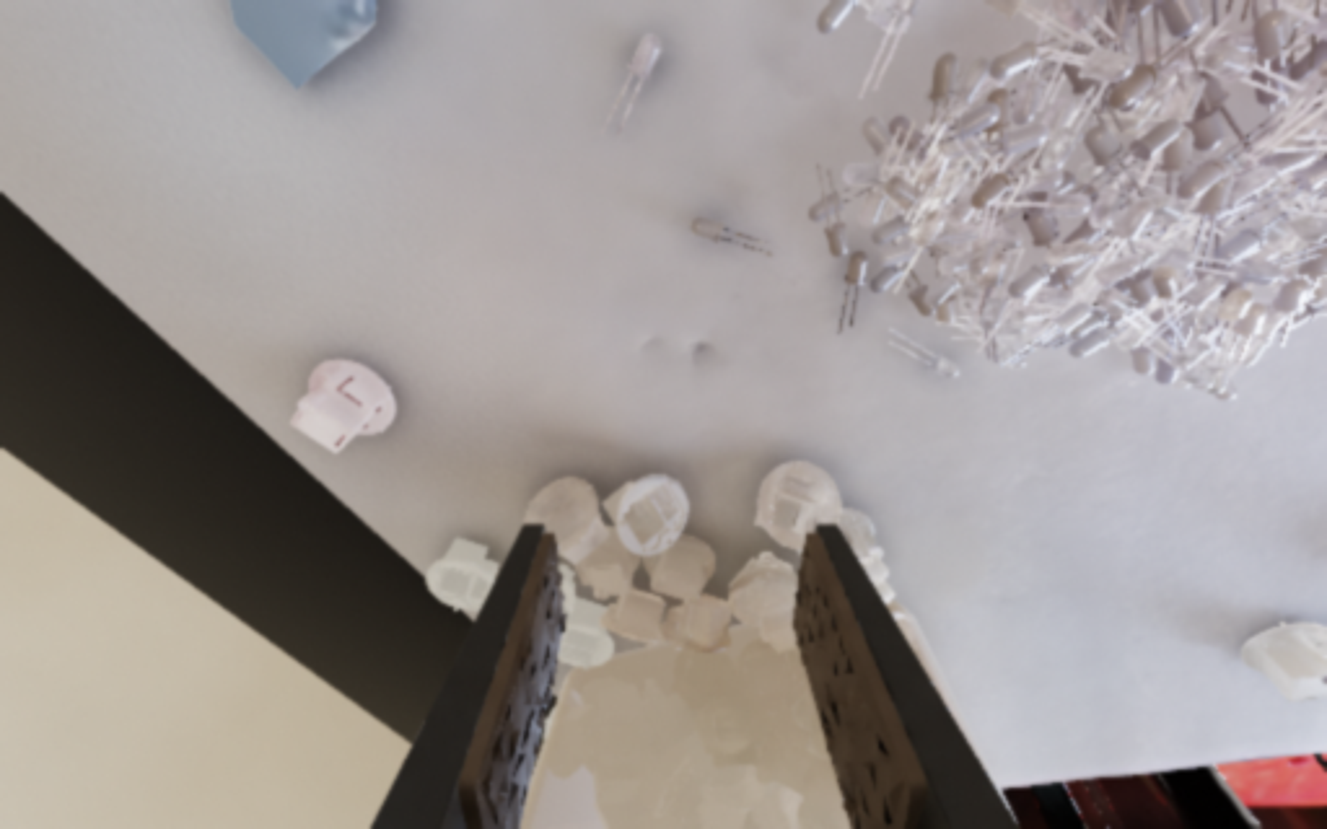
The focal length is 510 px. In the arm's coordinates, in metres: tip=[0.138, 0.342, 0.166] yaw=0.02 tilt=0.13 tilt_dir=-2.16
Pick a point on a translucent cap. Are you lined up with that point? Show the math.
Translucent cap: pixel (638, 516)
Going straight down, the gripper lands at: (691, 387)
Offset right in the image ~ -0.019 m
Offset up in the image ~ -0.054 m
Image right, in the arm's axes = (cos(yaw), sin(yaw)) = (cos(0.02), sin(0.02)) = (1.000, 0.020)
Image up, in the arm's axes = (-sin(yaw), cos(yaw)) = (-0.020, 1.000)
Move = offset right * image right + offset up * image up = -0.019 * (1.000, 0.020) + (-0.054) * (-0.020, 1.000) = (-0.018, -0.054) m
Goal = tip + move = (0.138, 0.342) + (-0.018, -0.054) = (0.120, 0.288) m
Distance to move = sqrt((-0.018)**2 + (-0.054)**2) = 0.057 m
Lined up (within 0.02 m)? 0.057 >= 0.02, so no
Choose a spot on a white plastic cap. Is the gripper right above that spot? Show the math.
White plastic cap: pixel (346, 410)
Going straight down, the gripper lands at: (691, 387)
Offset right in the image ~ -0.116 m
Offset up in the image ~ -0.007 m
Image right, in the arm's axes = (cos(yaw), sin(yaw)) = (cos(0.02), sin(0.02)) = (1.000, 0.020)
Image up, in the arm's axes = (-sin(yaw), cos(yaw)) = (-0.020, 1.000)
Move = offset right * image right + offset up * image up = -0.116 * (1.000, 0.020) + (-0.007) * (-0.020, 1.000) = (-0.116, -0.009) m
Goal = tip + move = (0.138, 0.342) + (-0.116, -0.009) = (0.022, 0.333) m
Distance to move = sqrt((-0.116)**2 + (-0.009)**2) = 0.116 m
Lined up (within 0.02 m)? 0.116 >= 0.02, so no
